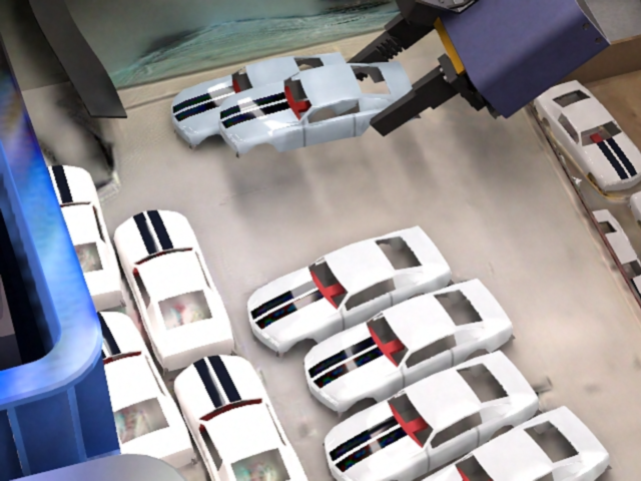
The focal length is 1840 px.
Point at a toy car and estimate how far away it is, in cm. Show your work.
Location: (392, 449)
Endpoints: (331, 471), (523, 377)
Apparent size = √((523 − 331)² + (471 − 377)²) = 214 px
True size ≈ 13.3 cm
Depth = focal length × true size / apparent size = 1840 × 13.3 / 214 = 114.4 cm
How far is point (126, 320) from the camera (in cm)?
116.5
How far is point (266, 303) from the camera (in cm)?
117.0
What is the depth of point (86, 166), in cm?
128.5
